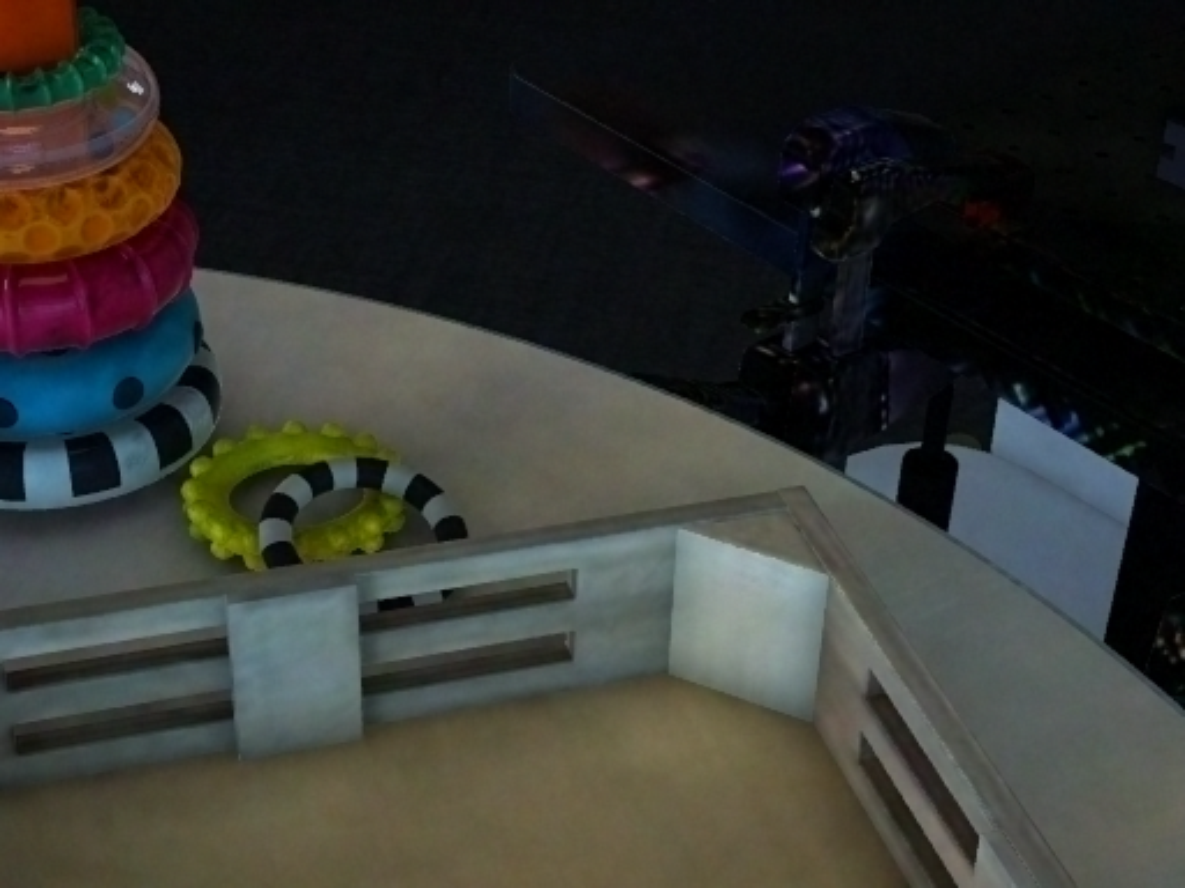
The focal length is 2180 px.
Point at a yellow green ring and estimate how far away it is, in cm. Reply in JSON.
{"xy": [244, 535], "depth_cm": 62.7}
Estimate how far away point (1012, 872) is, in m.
0.46
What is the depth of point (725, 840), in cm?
53.8
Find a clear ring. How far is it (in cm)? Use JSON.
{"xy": [63, 128], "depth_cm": 59.3}
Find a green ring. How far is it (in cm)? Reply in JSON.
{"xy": [19, 95], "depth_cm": 59.3}
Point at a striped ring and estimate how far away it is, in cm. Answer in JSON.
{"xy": [373, 477], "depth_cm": 63.8}
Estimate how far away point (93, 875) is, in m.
0.52
